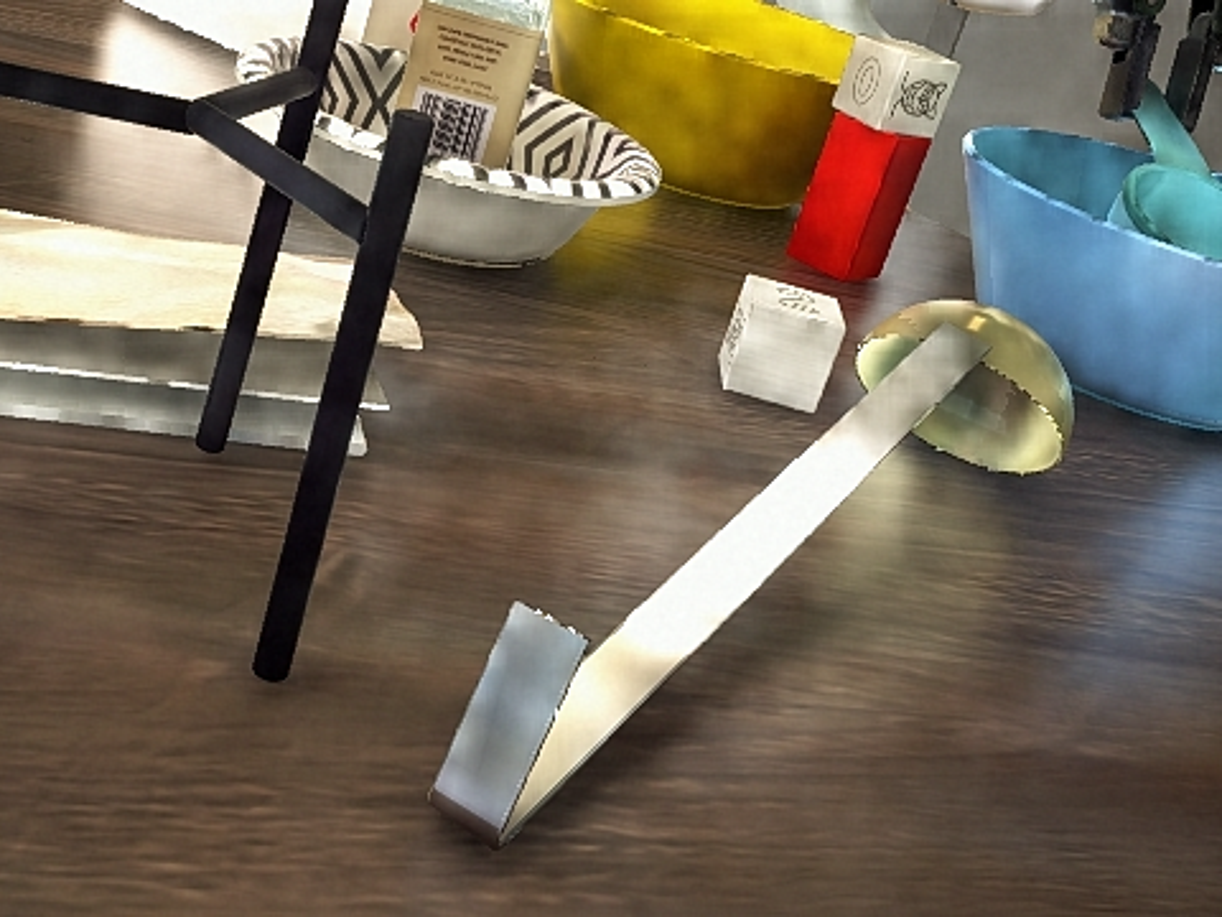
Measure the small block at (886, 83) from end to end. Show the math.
True size ≈ 4.1 cm
Edges: (845, 68), (947, 106)
Size in pixels = √((947 − 845)² + (106 − 68)²) = 109 px
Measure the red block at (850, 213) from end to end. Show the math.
True size ≈ 5.8 cm
Edges: (828, 274), (881, 132)
Size in pixels = √((881 − 828)² + (274 − 132)²) = 152 px
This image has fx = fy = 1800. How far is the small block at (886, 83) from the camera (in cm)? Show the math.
Depth = focal length × true size / size in pixels = 1800 × 4.1 / 109 = 67.7 cm
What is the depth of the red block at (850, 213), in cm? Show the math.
Depth = focal length × true size / size in pixels = 1800 × 5.8 / 152 = 68.7 cm
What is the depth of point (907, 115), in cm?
68.4
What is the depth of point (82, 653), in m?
0.34
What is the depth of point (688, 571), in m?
0.38
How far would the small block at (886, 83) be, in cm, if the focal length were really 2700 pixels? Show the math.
Depth = focal length × true size / size in pixels = 2700 × 4.1 / 109 = 101.6 cm
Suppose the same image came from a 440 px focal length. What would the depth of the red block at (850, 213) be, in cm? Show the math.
Depth = focal length × true size / size in pixels = 440 × 5.8 / 152 = 16.8 cm
